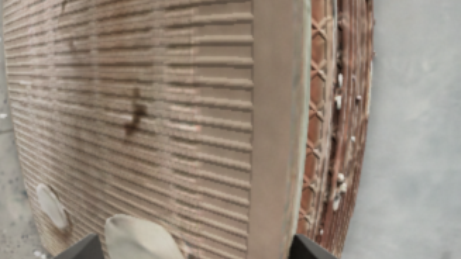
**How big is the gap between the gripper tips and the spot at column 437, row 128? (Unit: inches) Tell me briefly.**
7.7in.

